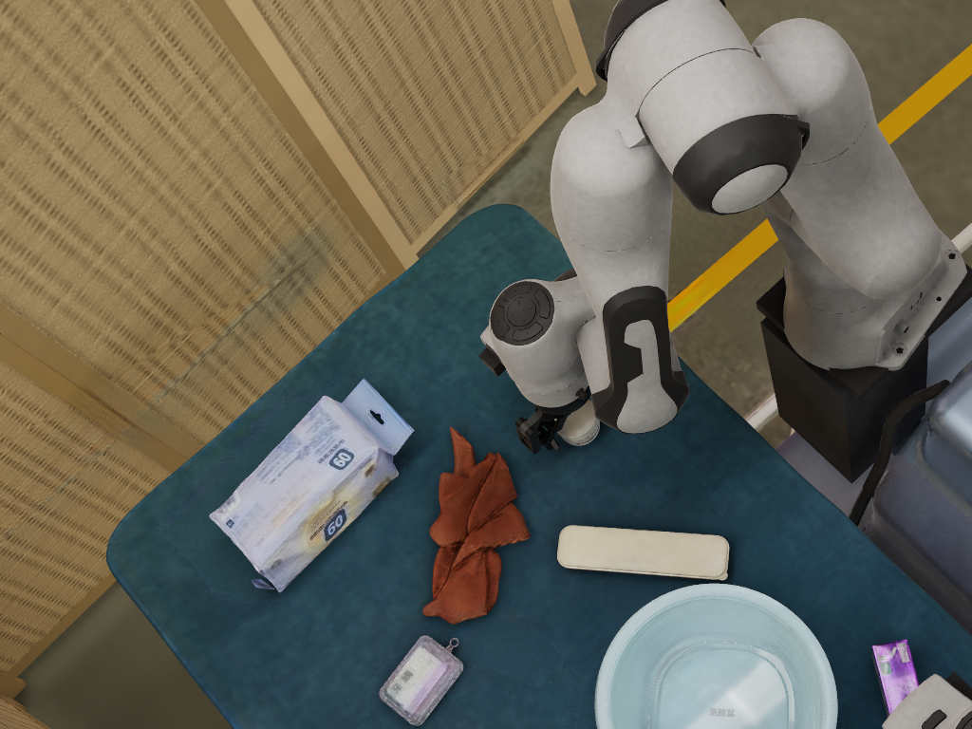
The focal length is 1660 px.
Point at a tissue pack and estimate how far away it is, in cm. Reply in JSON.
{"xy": [276, 511], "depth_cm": 196.6}
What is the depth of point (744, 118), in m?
1.32
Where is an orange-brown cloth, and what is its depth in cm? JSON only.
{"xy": [459, 557], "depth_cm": 196.7}
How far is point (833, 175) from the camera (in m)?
1.50
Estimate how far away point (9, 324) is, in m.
2.23
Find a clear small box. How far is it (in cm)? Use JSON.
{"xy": [415, 680], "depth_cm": 192.5}
